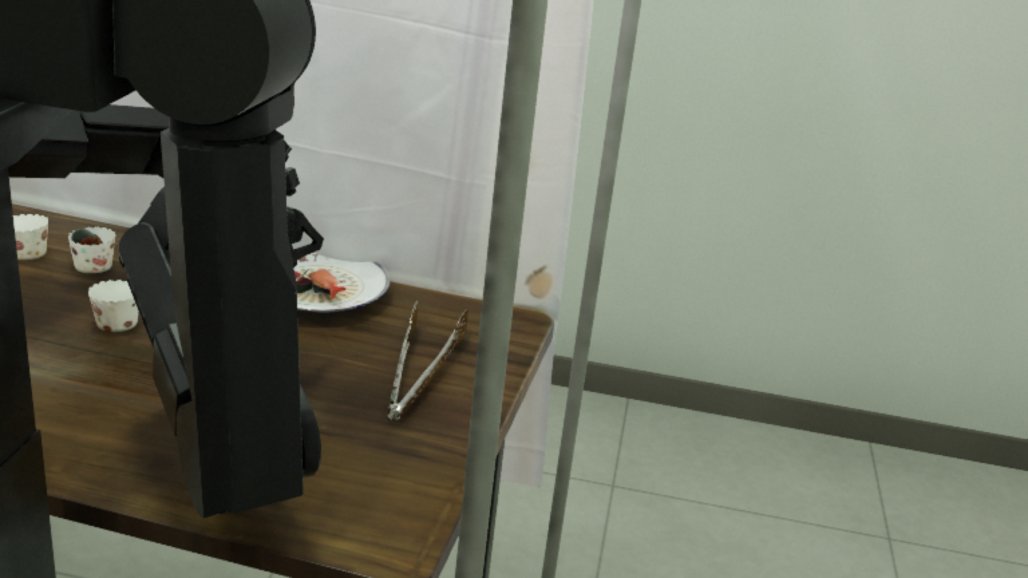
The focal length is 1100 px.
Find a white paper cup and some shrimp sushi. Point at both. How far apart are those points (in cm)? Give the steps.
White paper cup: pixel (84, 254), depth ~ 148.1 cm
Shrimp sushi: pixel (317, 277), depth ~ 147.8 cm
Difference across the image ~ 31.4 cm
Depth difference = 148.1 - 147.8 = 0.3 cm
Total distance = sqrt(difference across the image**2 + depth difference**2) = sqrt(31.4**2 + 0.3**2) = 31.4 cm
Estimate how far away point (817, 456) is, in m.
2.636
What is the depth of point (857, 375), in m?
2.662
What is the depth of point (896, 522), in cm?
243.0
